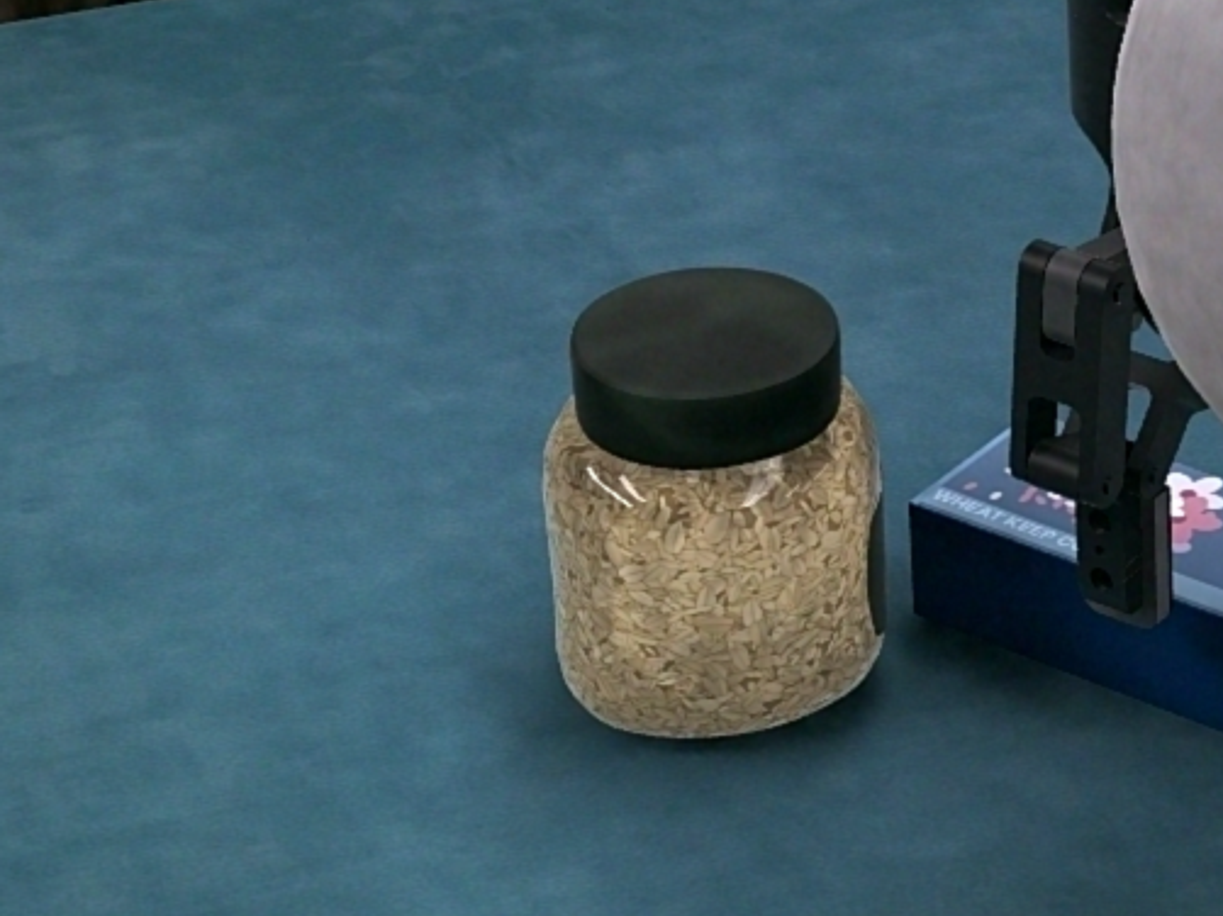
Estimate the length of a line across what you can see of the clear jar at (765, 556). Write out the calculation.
Real size ~ 8.1 cm
Edge pixels: (553, 574), (883, 547)
Size in pixels = sqrt((883 - 553)**2 + (574 - 547)**2) = 331 px
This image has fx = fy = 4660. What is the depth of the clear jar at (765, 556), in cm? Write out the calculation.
Depth = focal length * real size / size in pixels = 4660 * 8.1 / 331 = 114.0 cm
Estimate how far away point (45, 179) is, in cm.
143.0
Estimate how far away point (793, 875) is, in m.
1.103
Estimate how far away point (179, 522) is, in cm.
125.4
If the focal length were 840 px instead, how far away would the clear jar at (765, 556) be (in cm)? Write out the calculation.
Depth = focal length * real size / size in pixels = 840 * 8.1 / 331 = 20.6 cm
